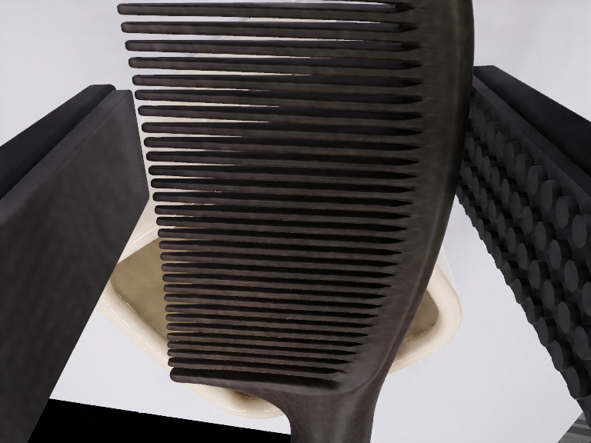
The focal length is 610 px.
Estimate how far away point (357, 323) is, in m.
0.121
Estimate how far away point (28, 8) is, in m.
0.225
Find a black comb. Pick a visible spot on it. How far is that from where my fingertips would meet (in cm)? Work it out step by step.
Where the fingertips would meet: at (294, 131), depth ~ 11.0 cm
Black comb: at (302, 222), depth ~ 10.7 cm
Forward = object depth - fingertip depth = 10.7 - 11.0 = -0.3 cm
Right of the fingertips ~ 0.1 cm
Down from the fingertips ~ 1.6 cm
Distance = sqrt(forward**2 + right**2 + down**2) = sqrt((-0.3)**2 + 0.1**2 + 1.6**2) = 1.6 cm
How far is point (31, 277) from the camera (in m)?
0.062
